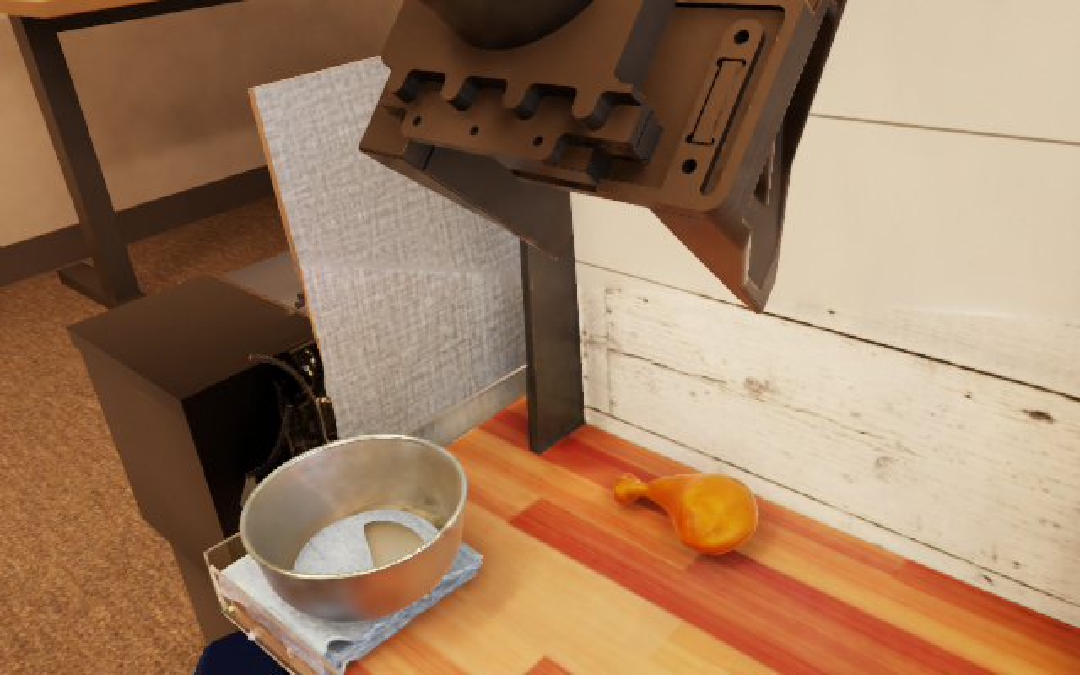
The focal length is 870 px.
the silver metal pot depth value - 51 cm
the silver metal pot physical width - 11 cm
